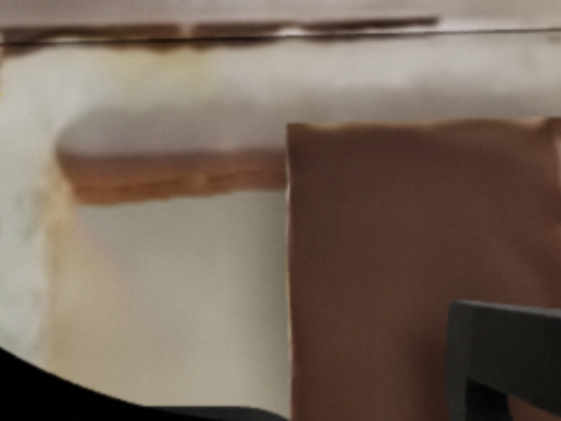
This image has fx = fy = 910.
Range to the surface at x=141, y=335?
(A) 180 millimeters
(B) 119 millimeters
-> A
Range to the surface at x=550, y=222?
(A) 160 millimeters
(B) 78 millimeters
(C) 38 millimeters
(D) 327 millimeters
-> A
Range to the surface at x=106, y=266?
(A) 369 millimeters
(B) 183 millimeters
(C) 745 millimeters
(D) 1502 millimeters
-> B
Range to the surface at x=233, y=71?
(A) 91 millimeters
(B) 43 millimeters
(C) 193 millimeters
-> C
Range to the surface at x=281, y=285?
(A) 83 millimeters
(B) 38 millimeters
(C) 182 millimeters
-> C
